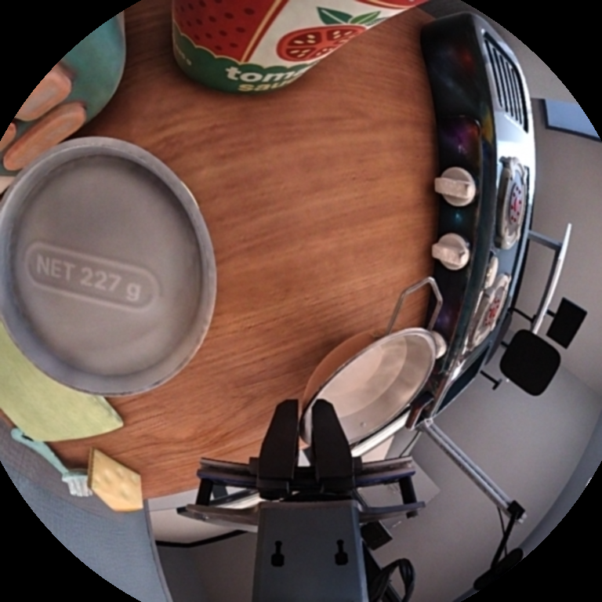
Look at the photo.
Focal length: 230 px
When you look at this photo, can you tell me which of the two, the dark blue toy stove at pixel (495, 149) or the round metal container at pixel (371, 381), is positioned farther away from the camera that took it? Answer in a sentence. The round metal container is further.
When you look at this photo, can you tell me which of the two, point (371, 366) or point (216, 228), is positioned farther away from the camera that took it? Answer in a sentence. Point (371, 366) is further.
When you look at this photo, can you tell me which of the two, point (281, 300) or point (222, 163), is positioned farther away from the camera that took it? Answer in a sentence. Point (281, 300) is further.
